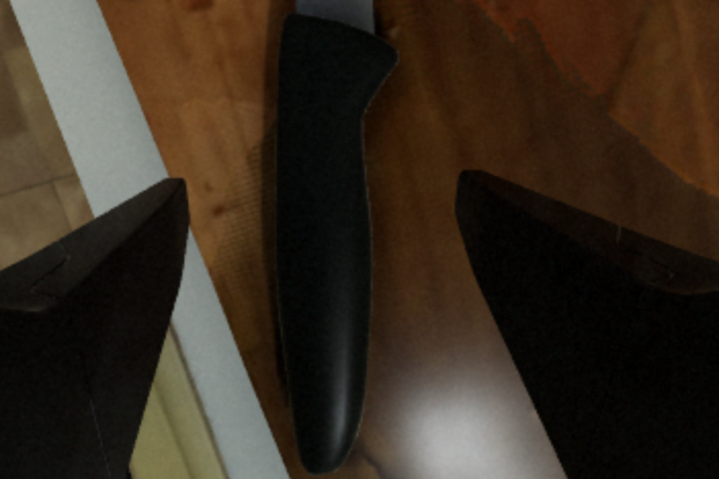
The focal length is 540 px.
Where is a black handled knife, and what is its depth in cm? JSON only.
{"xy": [324, 414], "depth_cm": 15.9}
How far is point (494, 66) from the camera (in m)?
0.15
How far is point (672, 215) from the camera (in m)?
0.16
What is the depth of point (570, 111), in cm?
15.7
